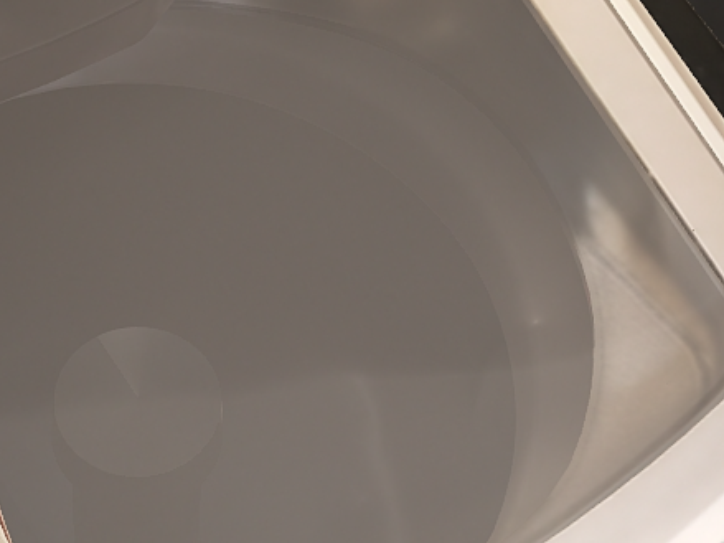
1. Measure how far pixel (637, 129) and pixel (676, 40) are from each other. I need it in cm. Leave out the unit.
20
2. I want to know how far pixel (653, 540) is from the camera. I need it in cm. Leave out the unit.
113
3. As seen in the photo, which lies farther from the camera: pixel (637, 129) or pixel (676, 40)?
pixel (676, 40)
